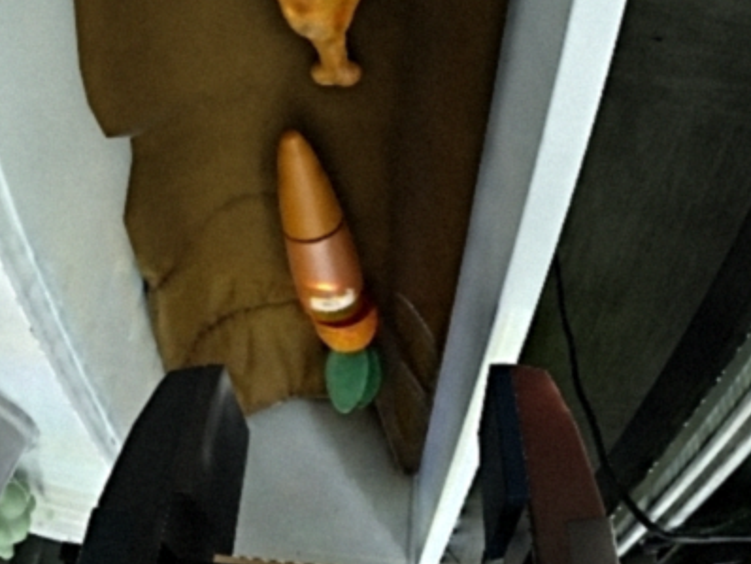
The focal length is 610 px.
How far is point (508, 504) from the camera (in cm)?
8.7
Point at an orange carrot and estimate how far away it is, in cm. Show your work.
Pixel: (338, 293)
Edge pixels: (313, 322), (375, 303)
Size in the image = sqrt((375 - 313)^2 + (322 - 303)^2) = 65 px
True size: about 3.4 cm
Depth = focal length * true size / size in the image = 610 * 3.4 / 65 = 31.9 cm
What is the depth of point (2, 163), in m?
0.145
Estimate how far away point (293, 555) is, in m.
0.331
